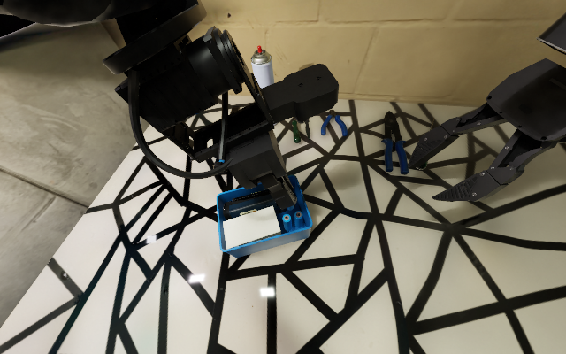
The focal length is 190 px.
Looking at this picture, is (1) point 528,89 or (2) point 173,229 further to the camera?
(2) point 173,229

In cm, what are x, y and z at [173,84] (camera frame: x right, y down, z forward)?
(-8.3, -7.1, 14.5)

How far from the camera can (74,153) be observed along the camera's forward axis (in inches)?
22.65

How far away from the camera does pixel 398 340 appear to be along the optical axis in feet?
1.116

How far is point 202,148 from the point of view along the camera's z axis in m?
0.220

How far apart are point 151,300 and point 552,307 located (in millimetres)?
775

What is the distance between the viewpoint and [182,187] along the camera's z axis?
0.543 meters

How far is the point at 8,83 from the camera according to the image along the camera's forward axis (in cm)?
44.8

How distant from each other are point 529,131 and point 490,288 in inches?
13.58

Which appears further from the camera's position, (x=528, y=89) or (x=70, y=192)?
(x=70, y=192)

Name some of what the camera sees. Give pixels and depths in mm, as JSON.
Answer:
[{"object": "blue handled cutters", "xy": [343, 131], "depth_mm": 590}, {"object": "blue handled pliers", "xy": [401, 155], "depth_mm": 526}]

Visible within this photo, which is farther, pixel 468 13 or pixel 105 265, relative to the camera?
pixel 468 13

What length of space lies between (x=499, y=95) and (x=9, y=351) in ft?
3.005

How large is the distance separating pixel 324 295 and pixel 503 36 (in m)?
0.807

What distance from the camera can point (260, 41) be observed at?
60.6cm

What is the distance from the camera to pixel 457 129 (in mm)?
269

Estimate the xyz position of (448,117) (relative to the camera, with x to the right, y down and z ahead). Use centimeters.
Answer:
(53.3, -19.2, 60.9)

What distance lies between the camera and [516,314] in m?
0.347
